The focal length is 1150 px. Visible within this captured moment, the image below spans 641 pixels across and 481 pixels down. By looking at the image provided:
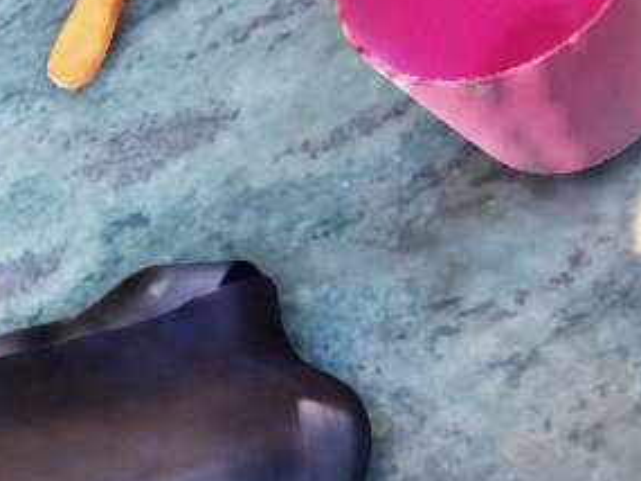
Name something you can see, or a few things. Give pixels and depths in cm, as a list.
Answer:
- orange plastic knife (86,57): 44.8 cm

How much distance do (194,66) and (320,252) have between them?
9.7 centimetres

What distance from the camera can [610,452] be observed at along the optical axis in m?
0.324

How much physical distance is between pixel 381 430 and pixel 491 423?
33 mm

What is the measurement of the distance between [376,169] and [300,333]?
0.059 metres

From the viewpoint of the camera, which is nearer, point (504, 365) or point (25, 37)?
point (504, 365)

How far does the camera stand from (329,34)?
16.15 inches

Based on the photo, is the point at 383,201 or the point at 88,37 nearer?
the point at 383,201

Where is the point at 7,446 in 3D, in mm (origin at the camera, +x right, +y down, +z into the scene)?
(-61, 40, 219)

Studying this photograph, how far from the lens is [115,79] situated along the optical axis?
0.447 meters

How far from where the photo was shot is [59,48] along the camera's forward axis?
0.455 m

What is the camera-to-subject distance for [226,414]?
0.883 feet

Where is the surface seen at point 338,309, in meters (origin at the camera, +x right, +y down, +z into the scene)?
(0.005, 0.022, 0.373)

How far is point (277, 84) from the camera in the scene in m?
0.413

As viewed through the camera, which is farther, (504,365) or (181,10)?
(181,10)

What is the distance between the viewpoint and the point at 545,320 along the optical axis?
34.4cm

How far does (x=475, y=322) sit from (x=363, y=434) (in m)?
0.047

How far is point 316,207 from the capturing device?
15.32 inches
